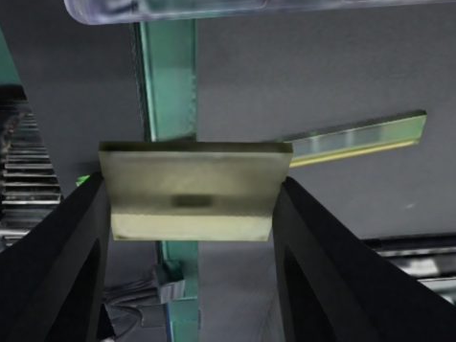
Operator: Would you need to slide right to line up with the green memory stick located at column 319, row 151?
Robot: Yep
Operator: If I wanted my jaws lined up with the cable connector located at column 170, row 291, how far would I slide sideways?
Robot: 8 millimeters to the left
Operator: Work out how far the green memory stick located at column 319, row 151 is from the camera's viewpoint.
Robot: 186 millimeters
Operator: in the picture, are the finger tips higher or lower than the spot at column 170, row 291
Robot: Higher
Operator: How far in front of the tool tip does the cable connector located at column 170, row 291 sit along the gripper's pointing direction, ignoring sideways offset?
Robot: 92 millimeters
